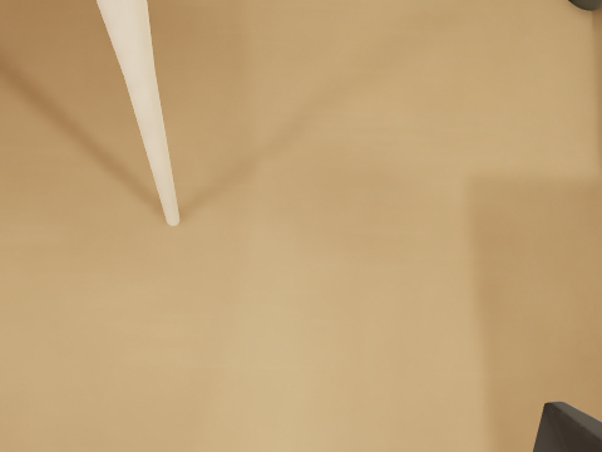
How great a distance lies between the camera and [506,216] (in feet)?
3.47

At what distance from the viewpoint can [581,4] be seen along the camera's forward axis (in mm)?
1196

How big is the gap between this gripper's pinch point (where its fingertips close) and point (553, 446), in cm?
5.0

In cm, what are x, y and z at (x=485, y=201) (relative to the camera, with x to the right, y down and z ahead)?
(31.3, -4.2, 106.1)

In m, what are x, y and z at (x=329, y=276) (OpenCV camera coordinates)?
(0.045, 0.081, 0.983)

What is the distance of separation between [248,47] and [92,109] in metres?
0.30

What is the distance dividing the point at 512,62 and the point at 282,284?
0.60 meters

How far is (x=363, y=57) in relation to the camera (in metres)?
1.11

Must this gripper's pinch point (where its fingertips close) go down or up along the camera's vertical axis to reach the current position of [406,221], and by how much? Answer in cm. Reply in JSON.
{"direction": "up", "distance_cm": 4.6}

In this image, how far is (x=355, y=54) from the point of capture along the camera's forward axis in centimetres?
111.1

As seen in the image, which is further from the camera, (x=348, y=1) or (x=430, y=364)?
(x=348, y=1)

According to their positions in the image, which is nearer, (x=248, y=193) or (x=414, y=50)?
(x=248, y=193)

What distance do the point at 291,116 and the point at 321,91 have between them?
0.07 m

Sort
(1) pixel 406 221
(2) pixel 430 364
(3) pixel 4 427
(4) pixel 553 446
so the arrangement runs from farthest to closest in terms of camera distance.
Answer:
1. (1) pixel 406 221
2. (2) pixel 430 364
3. (3) pixel 4 427
4. (4) pixel 553 446

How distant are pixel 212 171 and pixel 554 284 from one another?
1.948 feet

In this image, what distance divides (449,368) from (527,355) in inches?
5.11

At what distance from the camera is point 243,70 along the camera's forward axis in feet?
3.51

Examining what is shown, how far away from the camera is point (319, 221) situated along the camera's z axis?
1.01 metres

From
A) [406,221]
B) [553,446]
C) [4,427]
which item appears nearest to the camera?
[553,446]

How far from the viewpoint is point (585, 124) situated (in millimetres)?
1133

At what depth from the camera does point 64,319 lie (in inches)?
35.63

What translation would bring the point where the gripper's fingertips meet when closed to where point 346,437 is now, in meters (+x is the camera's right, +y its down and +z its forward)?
(0.075, 0.276, 0.810)

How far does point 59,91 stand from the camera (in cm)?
101.1

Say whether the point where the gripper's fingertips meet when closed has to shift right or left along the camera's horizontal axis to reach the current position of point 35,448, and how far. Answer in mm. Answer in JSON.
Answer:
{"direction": "left", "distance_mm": 369}

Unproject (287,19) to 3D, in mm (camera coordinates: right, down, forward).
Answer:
(-24, -375, 1113)

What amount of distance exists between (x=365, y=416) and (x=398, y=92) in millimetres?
556
